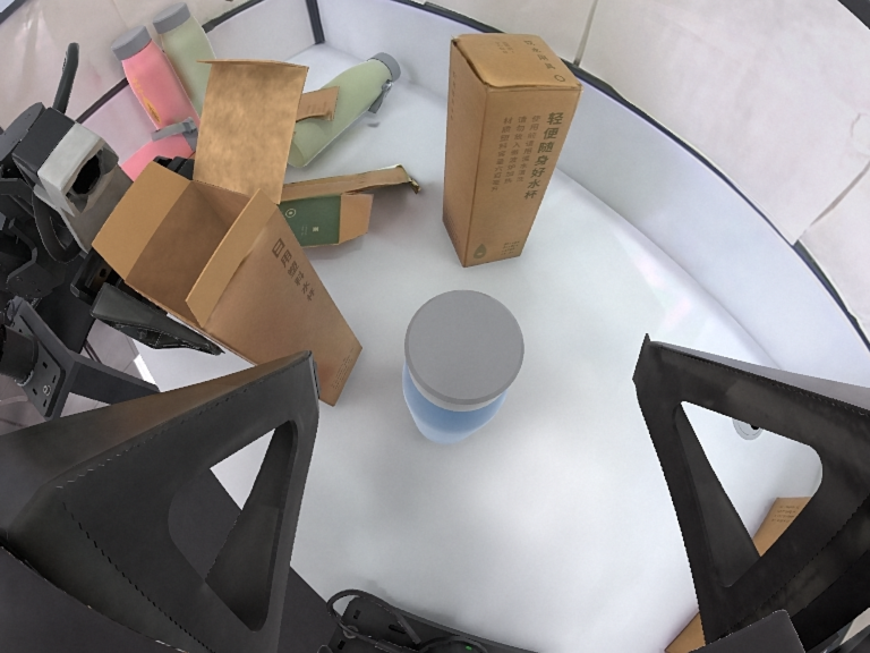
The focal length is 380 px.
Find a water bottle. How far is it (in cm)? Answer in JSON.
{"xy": [472, 327], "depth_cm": 13.9}
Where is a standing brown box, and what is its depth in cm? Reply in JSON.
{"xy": [530, 94], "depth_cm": 18.3}
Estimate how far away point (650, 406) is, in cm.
8.2
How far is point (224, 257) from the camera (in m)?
0.120
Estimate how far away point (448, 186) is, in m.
0.326
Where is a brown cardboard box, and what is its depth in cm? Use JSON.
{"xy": [193, 255], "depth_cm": 17.5}
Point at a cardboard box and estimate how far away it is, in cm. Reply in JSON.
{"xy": [348, 215], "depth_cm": 34.9}
